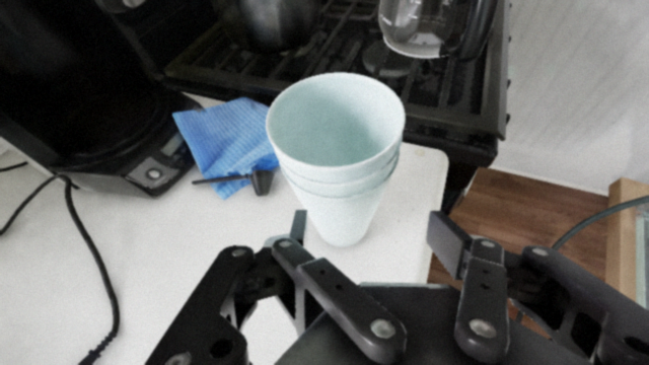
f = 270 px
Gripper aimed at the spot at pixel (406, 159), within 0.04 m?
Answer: no
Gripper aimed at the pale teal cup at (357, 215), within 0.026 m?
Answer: yes
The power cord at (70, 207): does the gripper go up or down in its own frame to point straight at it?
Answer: down
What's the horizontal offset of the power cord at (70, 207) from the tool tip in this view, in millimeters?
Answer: left: 303 mm
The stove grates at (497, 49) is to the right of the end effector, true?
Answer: yes
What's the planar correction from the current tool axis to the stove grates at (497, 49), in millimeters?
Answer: right: 244 mm, up: 145 mm
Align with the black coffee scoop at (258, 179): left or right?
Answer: left
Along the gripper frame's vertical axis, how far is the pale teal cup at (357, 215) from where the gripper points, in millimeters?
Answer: down: 13 mm
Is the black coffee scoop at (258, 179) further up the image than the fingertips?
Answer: yes
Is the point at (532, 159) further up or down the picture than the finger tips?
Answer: up
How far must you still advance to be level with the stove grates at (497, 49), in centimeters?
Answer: 29.4 cm
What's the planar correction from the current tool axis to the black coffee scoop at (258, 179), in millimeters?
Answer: left: 102 mm, down: 19 mm
